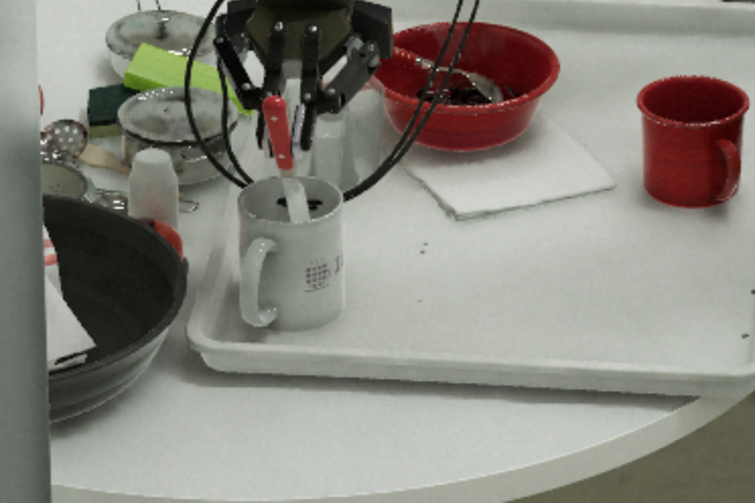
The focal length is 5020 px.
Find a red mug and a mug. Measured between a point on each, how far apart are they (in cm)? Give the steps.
Red mug: pixel (680, 132), depth ≈ 402.4 cm
Mug: pixel (287, 297), depth ≈ 385.9 cm
Offset across the image ≈ 33.4 cm
Depth offset = 402.4 − 385.9 = 16.5 cm
Total distance = √(offset across the image² + depth offset²) = √(33.4² + 16.5²) = 37.3 cm
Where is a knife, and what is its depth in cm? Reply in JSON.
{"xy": [279, 134], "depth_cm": 376.7}
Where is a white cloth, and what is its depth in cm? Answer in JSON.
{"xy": [469, 175], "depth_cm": 410.1}
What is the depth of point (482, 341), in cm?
386.1
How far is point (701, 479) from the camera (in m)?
5.09
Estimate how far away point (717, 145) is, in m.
4.02
